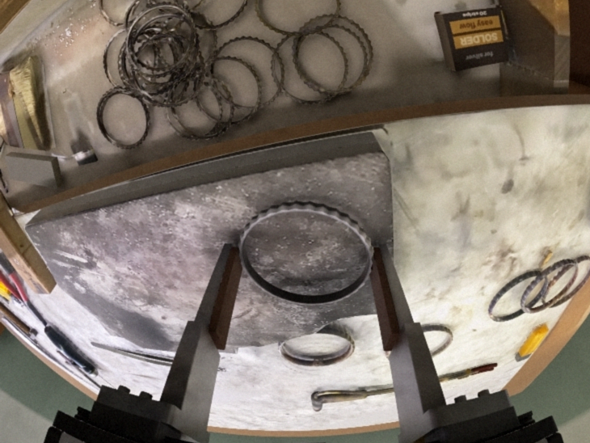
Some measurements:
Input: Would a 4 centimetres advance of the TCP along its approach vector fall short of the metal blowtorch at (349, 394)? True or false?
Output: false
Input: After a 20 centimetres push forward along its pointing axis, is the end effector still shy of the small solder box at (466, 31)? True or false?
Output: false
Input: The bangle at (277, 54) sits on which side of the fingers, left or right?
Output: left
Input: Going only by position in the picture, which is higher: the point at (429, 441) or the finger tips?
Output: the finger tips
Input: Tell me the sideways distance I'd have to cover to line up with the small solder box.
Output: right 13.9 centimetres
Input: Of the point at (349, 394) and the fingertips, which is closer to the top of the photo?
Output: the fingertips
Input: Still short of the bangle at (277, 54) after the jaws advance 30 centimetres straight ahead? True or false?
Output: false
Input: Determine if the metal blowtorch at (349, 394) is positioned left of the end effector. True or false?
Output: false
